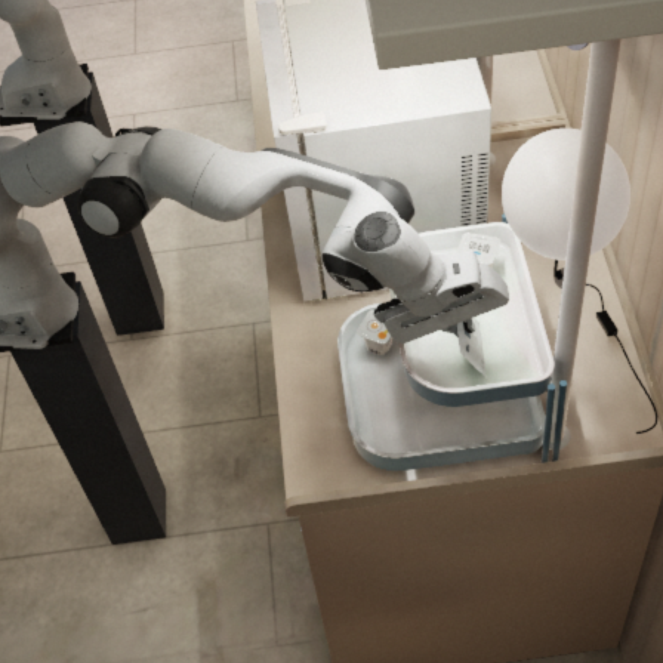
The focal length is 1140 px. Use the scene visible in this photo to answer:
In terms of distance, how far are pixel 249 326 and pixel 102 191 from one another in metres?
1.607

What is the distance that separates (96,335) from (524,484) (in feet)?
3.191

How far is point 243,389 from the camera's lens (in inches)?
126.27

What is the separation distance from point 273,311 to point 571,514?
68.7cm

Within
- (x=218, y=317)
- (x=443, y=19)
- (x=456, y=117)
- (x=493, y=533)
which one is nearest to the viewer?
(x=443, y=19)

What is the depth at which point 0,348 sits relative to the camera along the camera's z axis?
2.226 metres

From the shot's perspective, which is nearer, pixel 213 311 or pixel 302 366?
pixel 302 366

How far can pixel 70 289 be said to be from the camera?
2.270 meters

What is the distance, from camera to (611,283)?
2216 mm

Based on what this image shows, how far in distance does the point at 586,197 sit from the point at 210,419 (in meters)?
1.836

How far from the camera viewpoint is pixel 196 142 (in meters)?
1.734

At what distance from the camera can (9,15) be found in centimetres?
235.0

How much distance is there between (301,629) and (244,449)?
532 mm

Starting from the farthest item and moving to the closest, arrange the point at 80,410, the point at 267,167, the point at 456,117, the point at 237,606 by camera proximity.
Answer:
the point at 237,606 → the point at 80,410 → the point at 456,117 → the point at 267,167

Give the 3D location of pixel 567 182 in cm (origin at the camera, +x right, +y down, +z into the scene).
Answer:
(33.6, -21.1, 160.6)

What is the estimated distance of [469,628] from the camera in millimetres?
2490

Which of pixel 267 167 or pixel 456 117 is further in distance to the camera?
pixel 456 117

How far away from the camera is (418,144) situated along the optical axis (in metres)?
1.926

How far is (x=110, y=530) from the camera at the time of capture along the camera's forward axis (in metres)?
2.895

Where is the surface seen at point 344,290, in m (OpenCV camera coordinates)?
(0.025, -0.080, 2.223)

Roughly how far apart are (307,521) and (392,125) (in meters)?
0.706

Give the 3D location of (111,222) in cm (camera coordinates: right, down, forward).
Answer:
(-34.1, -16.9, 176.4)

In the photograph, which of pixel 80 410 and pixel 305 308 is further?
pixel 80 410
